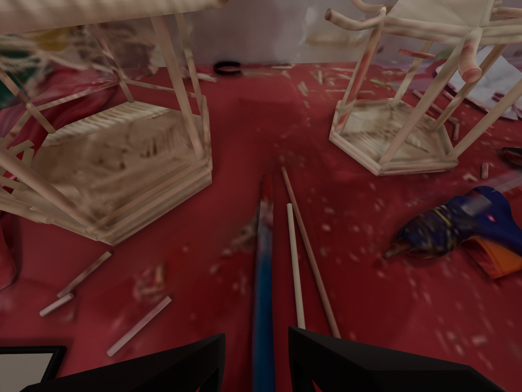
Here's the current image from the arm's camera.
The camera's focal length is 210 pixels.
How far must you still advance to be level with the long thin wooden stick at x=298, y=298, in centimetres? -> 5.2 centimetres
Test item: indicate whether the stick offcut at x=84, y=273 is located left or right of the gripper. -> left
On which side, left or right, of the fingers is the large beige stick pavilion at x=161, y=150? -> left
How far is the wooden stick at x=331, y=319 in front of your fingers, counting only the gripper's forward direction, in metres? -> 0.046 metres
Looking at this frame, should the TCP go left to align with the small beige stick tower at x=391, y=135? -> nope
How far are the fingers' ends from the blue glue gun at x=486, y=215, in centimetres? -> 21.0 centimetres
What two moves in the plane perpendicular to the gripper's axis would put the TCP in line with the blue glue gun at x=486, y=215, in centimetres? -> right by 18.8 centimetres and up by 6.0 centimetres
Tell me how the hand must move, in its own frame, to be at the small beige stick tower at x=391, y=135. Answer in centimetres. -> right by 15.9 centimetres, up by 15.6 centimetres and forward by 14.4 centimetres
